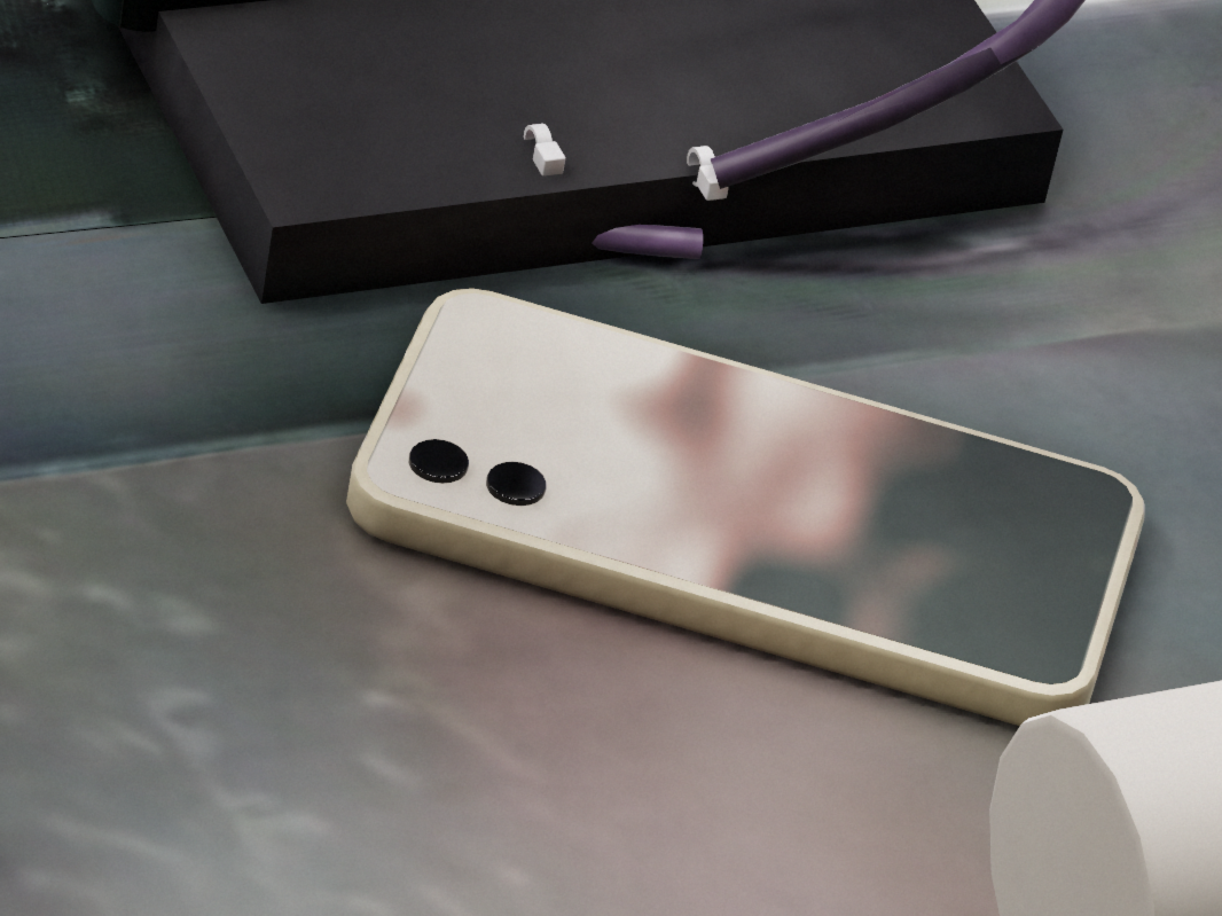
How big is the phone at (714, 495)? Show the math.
True size ~ 15.2 cm
Edges: (383, 399), (1116, 612)
Size in the image = sqrt((1116 - 383)**2 + (612 - 399)**2) = 763 px
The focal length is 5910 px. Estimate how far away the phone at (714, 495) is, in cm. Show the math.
Distance = focal length * true size / size in the image = 5910 * 15.2 / 763 = 117.7 cm
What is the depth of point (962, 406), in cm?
122.4
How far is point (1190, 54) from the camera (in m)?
1.333
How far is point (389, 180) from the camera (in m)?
1.217
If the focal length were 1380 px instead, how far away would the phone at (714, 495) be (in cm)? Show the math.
Distance = focal length * true size / size in the image = 1380 * 15.2 / 763 = 27.5 cm
